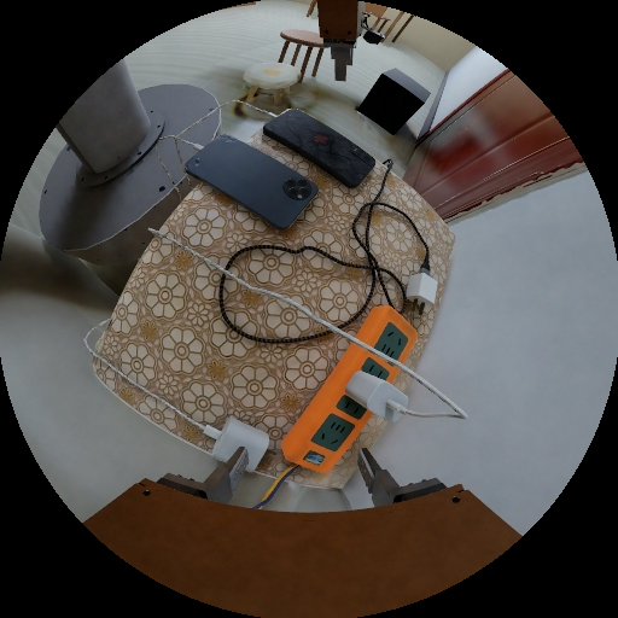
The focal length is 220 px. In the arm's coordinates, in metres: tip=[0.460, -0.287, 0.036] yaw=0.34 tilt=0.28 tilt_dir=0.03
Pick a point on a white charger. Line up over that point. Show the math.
White charger: at (243, 435)
Spot straight below the gripper: (287, 422)
Offset right in the picture ≈ -0.045 m
Offset up in the picture ≈ 0.004 m
Picture right, in the arm's axes = (cos(yaw), sin(yaw)) = (cos(0.34), sin(0.34)) = (0.943, 0.333)
Picture up, in the arm's axes = (-sin(yaw), cos(yaw)) = (-0.333, 0.943)
Move = offset right · picture right + offset up · picture up = -0.045 · (0.943, 0.333) + 0.004 · (-0.333, 0.943) = (-0.044, -0.011) m
New position = tip + move = (0.460, -0.287) + (-0.044, -0.011) = (0.416, -0.298) m
Distance to move = √((-0.044)² + (-0.011)²) = 0.045 m
Lined up before the move (within 0.02 m)? 0.045 ≥ 0.02, so no
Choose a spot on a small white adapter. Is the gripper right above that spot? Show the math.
Small white adapter: at (424, 292)
Spot straight below the gripper: (287, 422)
Offset right in the picture ≈ 0.150 m
Offset up in the picture ≈ 0.137 m
Picture right, in the arm's axes = (cos(yaw), sin(yaw)) = (cos(0.34), sin(0.34)) = (0.943, 0.333)
Picture up, in the arm's axes = (-sin(yaw), cos(yaw)) = (-0.333, 0.943)
Move = offset right · picture right + offset up · picture up = 0.150 · (0.943, 0.333) + 0.137 · (-0.333, 0.943) = (0.096, 0.179) m
New position = tip + move = (0.460, -0.287) + (0.096, 0.179) = (0.556, -0.108) m
Distance to move = √(0.096² + 0.179²) = 0.203 m
Lined up (within 0.02 m)? 0.203 ≥ 0.02, so no
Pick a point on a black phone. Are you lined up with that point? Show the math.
Black phone: at (350, 173)
Spot straight below the gripper: (287, 422)
Offset right in the picture ≈ 0.072 m
Offset up in the picture ≈ 0.283 m
Picture right, in the arm's axes = (cos(yaw), sin(yaw)) = (cos(0.34), sin(0.34)) = (0.943, 0.333)
Picture up, in the arm's axes = (-sin(yaw), cos(yaw)) = (-0.333, 0.943)
Move = offset right · picture right + offset up · picture up = 0.072 · (0.943, 0.333) + 0.283 · (-0.333, 0.943) = (-0.026, 0.291) m
New position = tip + move = (0.460, -0.287) + (-0.026, 0.291) = (0.434, 0.004) m
Distance to move = √((-0.026)² + 0.291²) = 0.292 m
Lined up (within 0.02 m)? 0.292 ≥ 0.02, so no
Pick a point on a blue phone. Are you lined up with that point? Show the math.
Blue phone: at (251, 167)
Spot straight below the gripper: (287, 422)
Offset right in the picture ≈ -0.044 m
Offset up in the picture ≈ 0.272 m
Picture right, in the arm's axes = (cos(yaw), sin(yaw)) = (cos(0.34), sin(0.34)) = (0.943, 0.333)
Picture up, in the arm's axes = (-sin(yaw), cos(yaw)) = (-0.333, 0.943)
Move = offset right · picture right + offset up · picture up = -0.044 · (0.943, 0.333) + 0.272 · (-0.333, 0.943) = (-0.132, 0.242) m
New position = tip + move = (0.460, -0.287) + (-0.132, 0.242) = (0.328, -0.045) m
Distance to move = √((-0.132)² + 0.242²) = 0.276 m
Lined up (within 0.02 m)? 0.276 ≥ 0.02, so no
